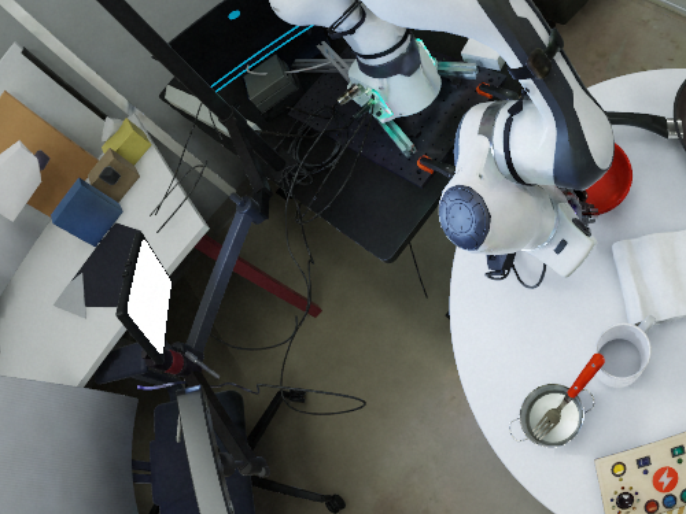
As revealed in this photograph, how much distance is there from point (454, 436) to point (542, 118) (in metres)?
1.230

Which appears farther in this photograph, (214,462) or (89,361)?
(89,361)

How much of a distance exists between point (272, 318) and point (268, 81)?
1040 mm

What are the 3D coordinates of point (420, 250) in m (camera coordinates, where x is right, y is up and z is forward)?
(0.279, 0.024, 1.726)

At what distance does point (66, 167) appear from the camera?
1.534m

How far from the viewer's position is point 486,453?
4.440ft

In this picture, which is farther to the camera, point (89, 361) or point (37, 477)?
point (89, 361)

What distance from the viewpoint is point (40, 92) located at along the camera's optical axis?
134.9 cm

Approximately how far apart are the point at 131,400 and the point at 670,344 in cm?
140.0

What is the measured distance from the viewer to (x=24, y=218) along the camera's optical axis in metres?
1.568

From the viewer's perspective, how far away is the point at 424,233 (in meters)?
1.744

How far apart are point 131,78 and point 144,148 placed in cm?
33.4

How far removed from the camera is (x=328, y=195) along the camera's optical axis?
101.8 cm

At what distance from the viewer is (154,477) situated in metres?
1.360

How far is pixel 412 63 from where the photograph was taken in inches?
33.15

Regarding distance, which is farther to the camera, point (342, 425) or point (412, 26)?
point (342, 425)

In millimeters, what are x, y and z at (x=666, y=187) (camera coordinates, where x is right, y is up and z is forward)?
(563, 119, 705)
